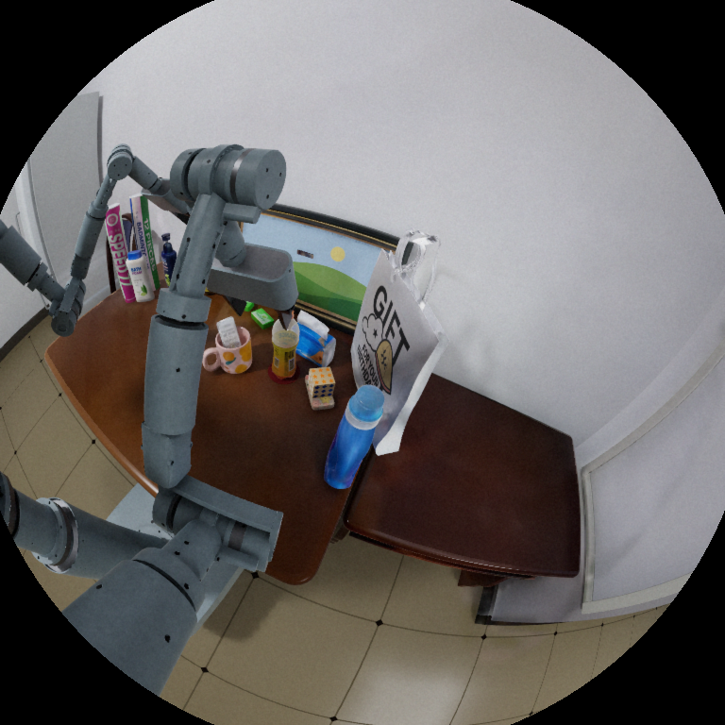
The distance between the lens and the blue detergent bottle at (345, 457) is forty-five centimetres.
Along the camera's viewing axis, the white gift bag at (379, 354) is sixty-two centimetres out.
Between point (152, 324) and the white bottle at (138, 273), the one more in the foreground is point (152, 324).
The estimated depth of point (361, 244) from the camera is seventy-four centimetres.
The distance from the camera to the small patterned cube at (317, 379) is sixty-five centimetres.
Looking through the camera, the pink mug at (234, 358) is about sixty-four centimetres away.
